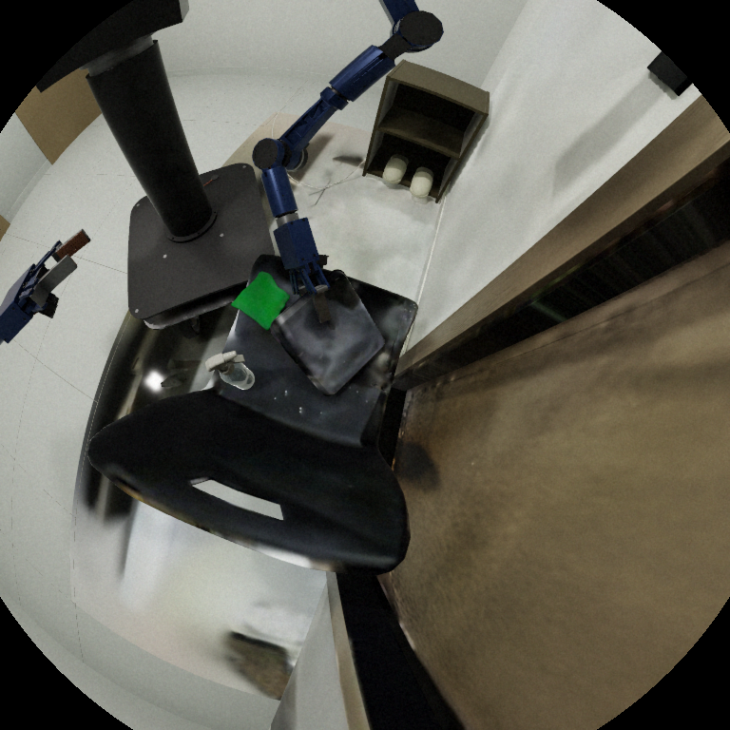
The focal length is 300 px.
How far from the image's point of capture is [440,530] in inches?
22.75

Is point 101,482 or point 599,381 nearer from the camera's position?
point 599,381

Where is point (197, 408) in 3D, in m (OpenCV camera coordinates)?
(-0.321, 0.083, 0.505)

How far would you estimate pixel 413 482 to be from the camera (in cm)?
83.2

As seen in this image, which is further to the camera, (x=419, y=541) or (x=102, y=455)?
(x=419, y=541)

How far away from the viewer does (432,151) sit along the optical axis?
1349 millimetres

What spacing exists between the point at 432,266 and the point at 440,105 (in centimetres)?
89.0

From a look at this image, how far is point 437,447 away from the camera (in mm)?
734

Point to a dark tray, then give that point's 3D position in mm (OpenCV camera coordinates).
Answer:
(325, 347), at (-80, -35, 597)

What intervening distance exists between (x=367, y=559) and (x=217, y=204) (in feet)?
3.348

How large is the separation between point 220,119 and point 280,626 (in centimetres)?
285.0

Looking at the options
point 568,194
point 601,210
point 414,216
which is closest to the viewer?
point 601,210

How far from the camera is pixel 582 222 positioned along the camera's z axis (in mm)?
256

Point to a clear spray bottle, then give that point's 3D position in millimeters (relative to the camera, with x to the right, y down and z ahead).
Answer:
(244,378), at (-239, 27, 559)

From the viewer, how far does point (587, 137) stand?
0.266m

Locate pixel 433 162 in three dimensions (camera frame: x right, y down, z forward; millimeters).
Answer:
(399, -1174, 1417)

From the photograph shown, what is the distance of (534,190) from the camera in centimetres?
42.7

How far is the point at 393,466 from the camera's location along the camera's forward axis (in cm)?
107.6

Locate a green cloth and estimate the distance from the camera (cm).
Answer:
(264,303), 65.9 cm

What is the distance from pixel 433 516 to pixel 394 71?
61.67 inches
